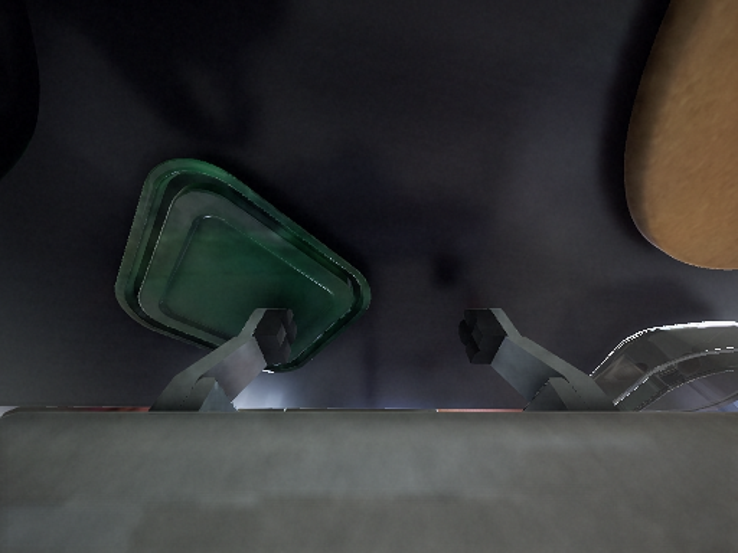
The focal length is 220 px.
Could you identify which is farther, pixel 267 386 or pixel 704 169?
pixel 267 386

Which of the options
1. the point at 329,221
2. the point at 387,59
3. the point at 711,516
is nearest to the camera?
the point at 711,516

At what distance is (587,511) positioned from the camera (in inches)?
1.53

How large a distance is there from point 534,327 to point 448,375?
6.4cm

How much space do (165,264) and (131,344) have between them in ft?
0.252

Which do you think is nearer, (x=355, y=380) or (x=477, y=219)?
(x=477, y=219)

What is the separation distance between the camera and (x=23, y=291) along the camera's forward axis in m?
0.099

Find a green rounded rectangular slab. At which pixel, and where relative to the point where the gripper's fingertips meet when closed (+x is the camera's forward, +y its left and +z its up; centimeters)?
(231, 238), offset (-2.0, 5.6, 3.3)

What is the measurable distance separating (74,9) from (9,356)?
0.597 feet

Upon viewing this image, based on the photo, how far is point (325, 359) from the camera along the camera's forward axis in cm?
14.0

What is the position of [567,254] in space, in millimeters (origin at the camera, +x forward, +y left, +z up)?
(103, -93, 10)

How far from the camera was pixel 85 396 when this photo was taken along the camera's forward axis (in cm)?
15.0

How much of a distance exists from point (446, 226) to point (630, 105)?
0.215 ft

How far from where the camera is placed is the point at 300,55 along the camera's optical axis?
60 millimetres

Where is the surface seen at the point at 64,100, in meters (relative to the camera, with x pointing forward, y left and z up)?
(0.062, 0.086, 0.050)

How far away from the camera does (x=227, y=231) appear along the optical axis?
0.268ft

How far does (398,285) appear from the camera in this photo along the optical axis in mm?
109

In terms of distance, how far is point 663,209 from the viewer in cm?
8.2
